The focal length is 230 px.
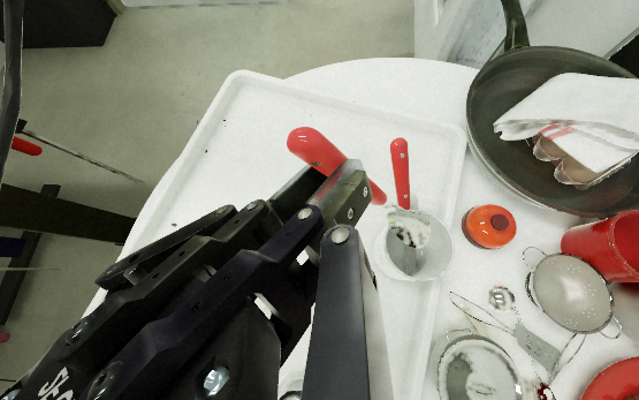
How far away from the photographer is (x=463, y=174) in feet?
1.25

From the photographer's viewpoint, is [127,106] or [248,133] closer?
[248,133]

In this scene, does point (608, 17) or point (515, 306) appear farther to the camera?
point (608, 17)

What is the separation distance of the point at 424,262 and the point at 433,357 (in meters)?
0.12

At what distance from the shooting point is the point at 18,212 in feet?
1.50

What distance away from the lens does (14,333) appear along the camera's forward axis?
1.09m

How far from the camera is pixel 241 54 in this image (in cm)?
149.9

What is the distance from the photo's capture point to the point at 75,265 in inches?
45.86

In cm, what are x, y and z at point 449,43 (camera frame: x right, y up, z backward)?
(50.7, 60.8, -86.3)

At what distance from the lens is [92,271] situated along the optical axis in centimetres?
114.9

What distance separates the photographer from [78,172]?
132.4cm

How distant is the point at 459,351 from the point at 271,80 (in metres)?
0.51

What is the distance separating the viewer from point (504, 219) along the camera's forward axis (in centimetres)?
31.2

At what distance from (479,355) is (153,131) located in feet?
5.46

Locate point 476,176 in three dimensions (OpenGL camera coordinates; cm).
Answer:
(26.8, 4.0, -37.9)

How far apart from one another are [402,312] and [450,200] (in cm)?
18.1

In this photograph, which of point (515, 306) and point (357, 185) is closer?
point (357, 185)

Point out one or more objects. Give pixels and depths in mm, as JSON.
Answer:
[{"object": "red handled spoon", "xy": [317, 146], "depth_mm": 94}, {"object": "orange kitchen timer", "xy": [497, 232], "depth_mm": 313}, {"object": "small spatula", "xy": [553, 357], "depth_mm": 291}, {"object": "white towel", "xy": [608, 108], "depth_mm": 296}]
